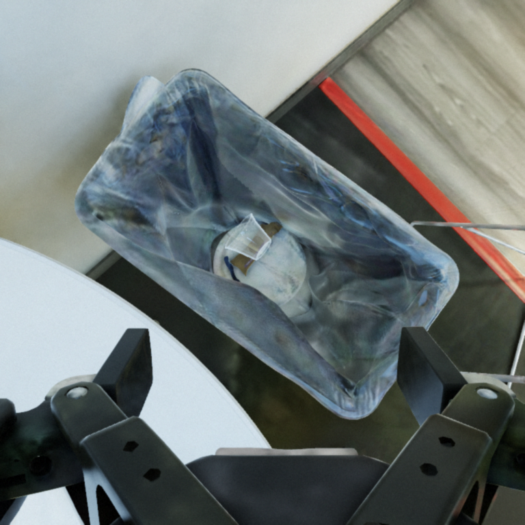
Along the gripper's pointing direction, the spot at pixel [87, 357] lies ahead of the fingertips by 10.7cm.
Along the gripper's pointing direction, the spot at pixel [52, 382] lies ahead of the fingertips by 9.9cm.
Along the gripper's pointing direction, the spot at pixel [18, 405] lies ahead of the fingertips by 9.2cm.
With respect to the gripper tips, the lateral displacement of the spot at pixel [52, 382] is 14.1cm left.
In the wrist camera view, aligning the jaws with the spot at pixel [18, 405] takes a move of 16.2cm left and 9.3cm down.
The TCP, moving up or down in the tool frame to center on the spot at pixel [87, 357], needs to go 6.7cm down.
The lateral offset of the spot at pixel [87, 357] from the gripper fingertips is 12.0cm left.
